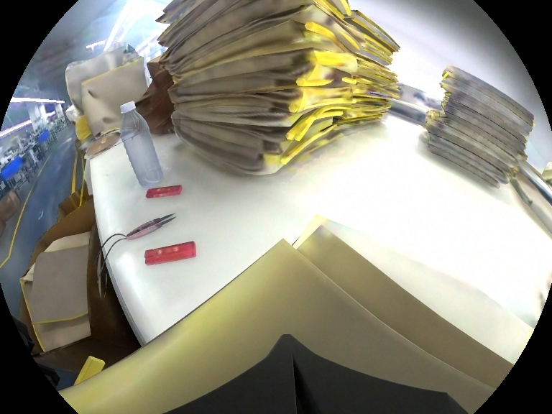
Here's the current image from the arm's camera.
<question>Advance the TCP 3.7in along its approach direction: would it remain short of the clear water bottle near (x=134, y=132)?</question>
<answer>Yes.</answer>
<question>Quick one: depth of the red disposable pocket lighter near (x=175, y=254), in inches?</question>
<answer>9.3in.</answer>
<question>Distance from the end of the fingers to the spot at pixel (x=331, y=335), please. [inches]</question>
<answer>1.7in.</answer>
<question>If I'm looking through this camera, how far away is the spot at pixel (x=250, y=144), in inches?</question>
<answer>13.8in.</answer>
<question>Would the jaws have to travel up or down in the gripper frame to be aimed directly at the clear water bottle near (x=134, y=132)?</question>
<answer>Up.</answer>
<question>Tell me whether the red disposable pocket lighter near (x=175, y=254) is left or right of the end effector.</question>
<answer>Left.</answer>
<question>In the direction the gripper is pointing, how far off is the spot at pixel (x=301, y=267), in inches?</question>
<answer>2.5in.</answer>
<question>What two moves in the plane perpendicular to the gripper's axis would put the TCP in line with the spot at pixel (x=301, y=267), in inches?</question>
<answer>0.6in right / 0.9in up.</answer>
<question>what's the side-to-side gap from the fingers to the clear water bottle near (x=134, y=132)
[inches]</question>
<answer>10.4in left.</answer>
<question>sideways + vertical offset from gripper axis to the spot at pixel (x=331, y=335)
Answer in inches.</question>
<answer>1.2in right / 0.6in down.</answer>
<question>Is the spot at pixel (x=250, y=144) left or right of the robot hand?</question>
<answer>Left.</answer>
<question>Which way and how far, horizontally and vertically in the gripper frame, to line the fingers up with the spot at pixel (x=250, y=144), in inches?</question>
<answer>2.0in left / 7.6in up.</answer>
